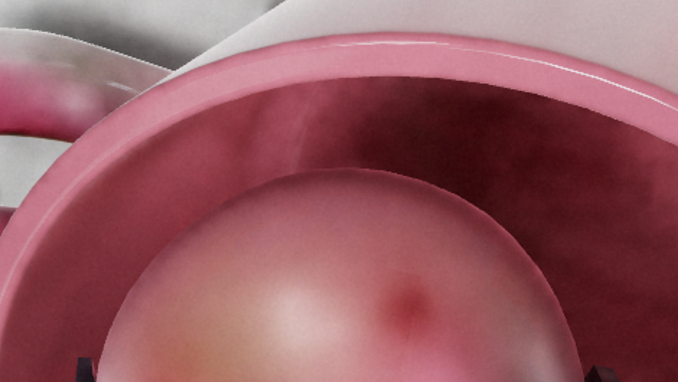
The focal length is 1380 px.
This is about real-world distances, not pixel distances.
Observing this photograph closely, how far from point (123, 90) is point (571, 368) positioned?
0.088 metres

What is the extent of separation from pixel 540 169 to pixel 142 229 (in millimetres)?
60

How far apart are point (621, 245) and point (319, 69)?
93 millimetres

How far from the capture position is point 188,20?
212mm

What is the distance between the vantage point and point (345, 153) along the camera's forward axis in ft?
0.675

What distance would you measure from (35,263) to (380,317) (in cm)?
3.9

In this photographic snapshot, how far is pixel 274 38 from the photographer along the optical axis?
4.83 inches

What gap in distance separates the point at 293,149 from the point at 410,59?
93mm

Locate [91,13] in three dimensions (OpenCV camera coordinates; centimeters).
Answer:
(-3.9, -2.8, 21.7)

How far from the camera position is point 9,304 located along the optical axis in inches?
5.49

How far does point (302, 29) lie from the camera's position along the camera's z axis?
123 millimetres

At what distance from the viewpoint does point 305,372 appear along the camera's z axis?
4.77 inches

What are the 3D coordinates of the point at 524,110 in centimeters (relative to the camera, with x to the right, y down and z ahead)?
(2.6, -1.1, 19.4)

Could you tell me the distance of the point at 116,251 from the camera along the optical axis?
165 millimetres

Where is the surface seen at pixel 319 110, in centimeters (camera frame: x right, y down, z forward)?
(-0.3, -1.2, 20.3)

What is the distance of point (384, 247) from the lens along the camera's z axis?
12.4cm

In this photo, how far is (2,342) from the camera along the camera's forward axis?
0.467 ft
